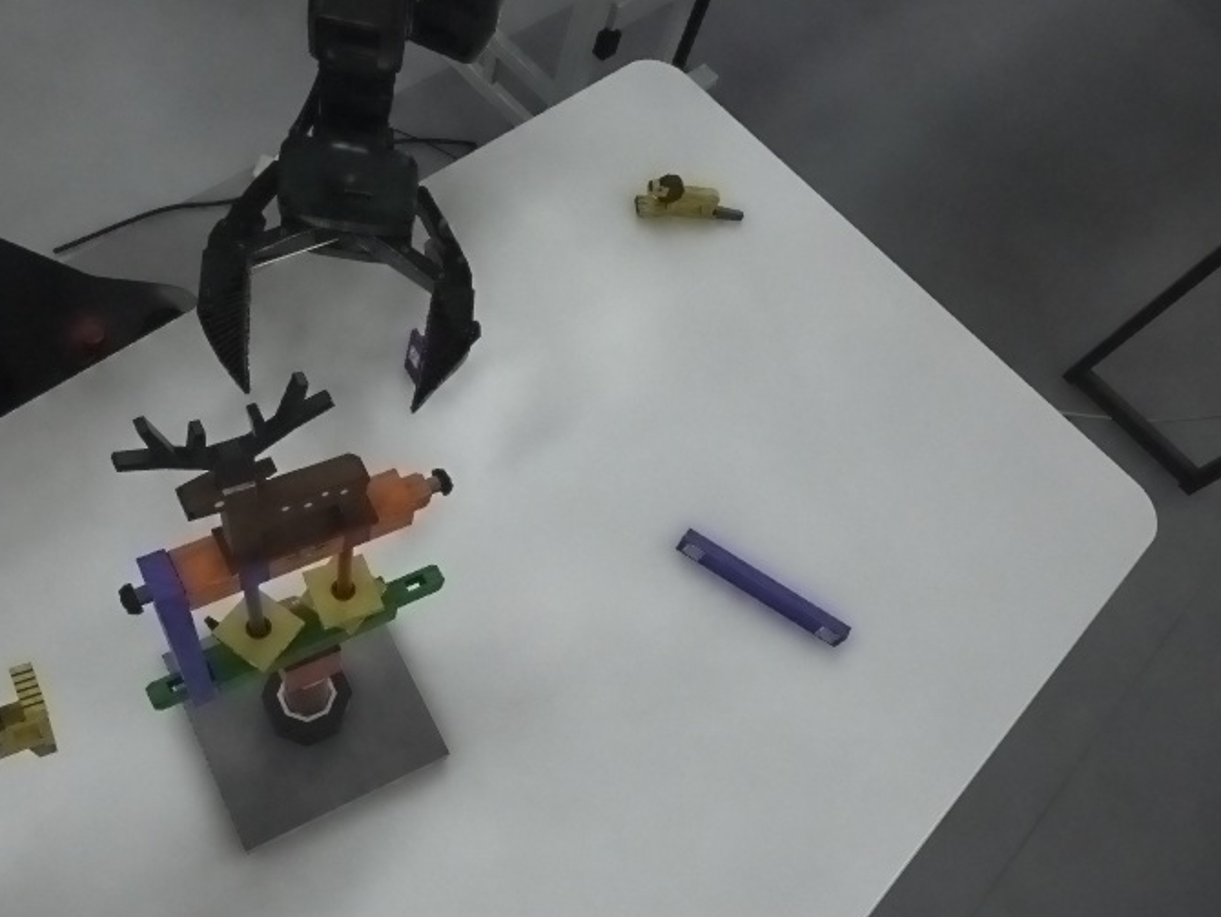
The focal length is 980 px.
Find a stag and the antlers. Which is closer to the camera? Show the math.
Stag: at (283, 525), depth ≈ 35.1 cm
Antlers: at (234, 465), depth ≈ 29.0 cm
Compare the depths: 29.0 < 35.1
Closer: antlers
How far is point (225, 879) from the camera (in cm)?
54.0
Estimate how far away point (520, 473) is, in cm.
67.9
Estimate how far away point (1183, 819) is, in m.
1.626
